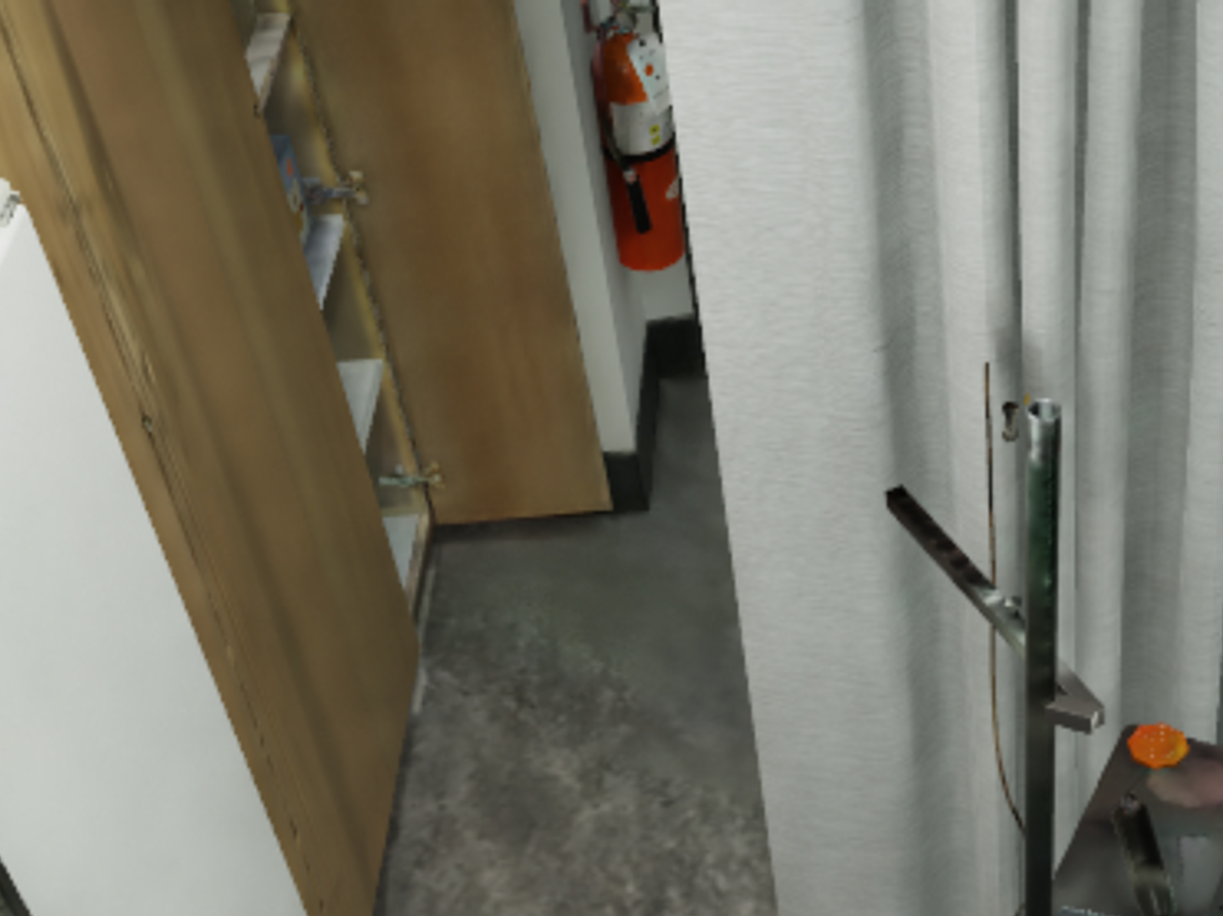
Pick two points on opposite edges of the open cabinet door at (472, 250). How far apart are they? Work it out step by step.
True span ≈ 32.6 cm
Edges: (366, 272), (560, 233)
Span in the image = √((560 - 366)² + (272 - 233)²) = 198 px
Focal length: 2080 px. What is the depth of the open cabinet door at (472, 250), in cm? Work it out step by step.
Depth = focal length · true span / span in the image = 2080 · 32.6 / 198 = 342.5 cm
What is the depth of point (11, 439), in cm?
163.3
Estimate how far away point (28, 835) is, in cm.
162.0
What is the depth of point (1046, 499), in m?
1.648
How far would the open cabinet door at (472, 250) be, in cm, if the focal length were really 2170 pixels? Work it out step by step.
Depth = focal length · true span / span in the image = 2170 · 32.6 / 198 = 357.3 cm
